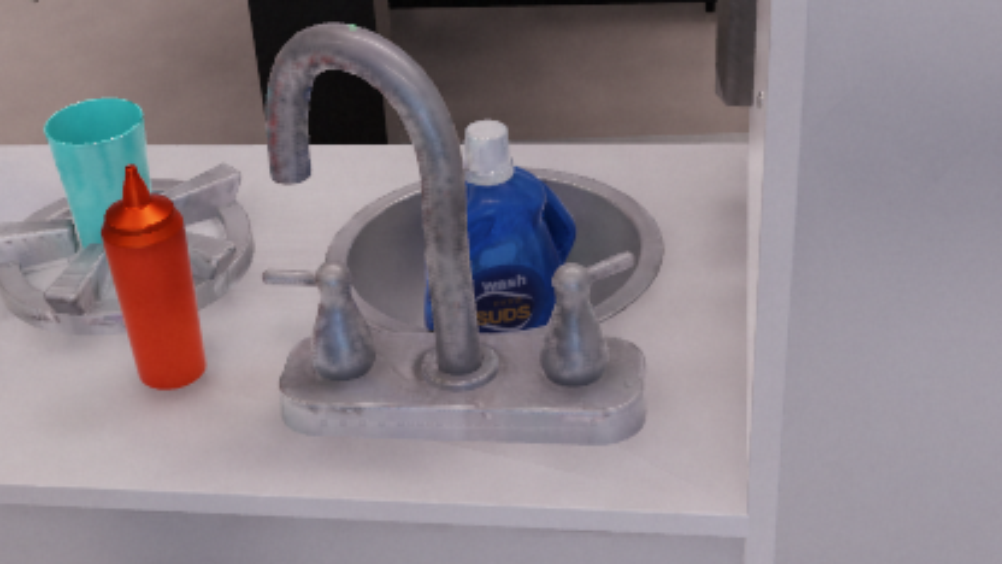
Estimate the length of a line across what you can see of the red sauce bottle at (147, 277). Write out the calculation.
True size ≈ 3.4 cm
Edge pixels: (113, 286), (190, 267)
Size in pixels = √((190 - 113)² + (286 - 267)²) = 79 px
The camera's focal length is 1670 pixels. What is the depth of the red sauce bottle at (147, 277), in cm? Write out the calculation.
Distance from the camera = focal length · true size / size in pixels = 1670 · 3.4 / 79 = 71.9 cm
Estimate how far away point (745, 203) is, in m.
0.835
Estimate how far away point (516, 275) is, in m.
0.807
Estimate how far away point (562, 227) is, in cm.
81.9
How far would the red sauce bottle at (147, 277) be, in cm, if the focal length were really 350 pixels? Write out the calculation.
Distance from the camera = focal length · true size / size in pixels = 350 · 3.4 / 79 = 15.1 cm
